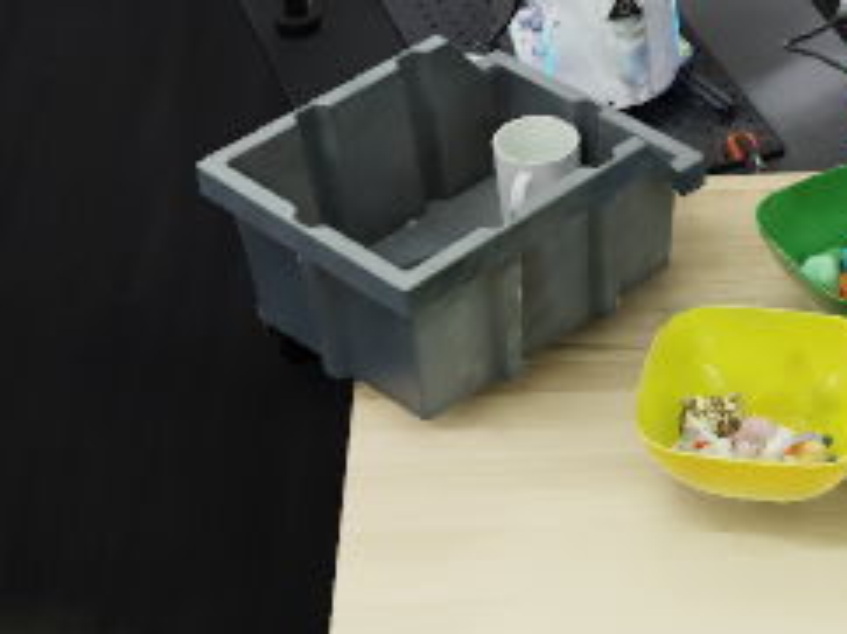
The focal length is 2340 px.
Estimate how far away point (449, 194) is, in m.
2.225
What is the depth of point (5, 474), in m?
3.319
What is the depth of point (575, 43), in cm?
243.2
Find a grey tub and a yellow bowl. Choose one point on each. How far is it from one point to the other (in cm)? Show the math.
Grey tub: at (428, 103), depth ≈ 216.1 cm
Yellow bowl: at (768, 359), depth ≈ 200.0 cm
Difference in the image plane ≈ 39.7 cm
Depth difference = 216.1 - 200.0 = 16.1 cm
Total distance = sqrt(difference in the image plane^2 + depth difference^2) = sqrt(39.7^2 + 16.1^2) = 42.8 cm
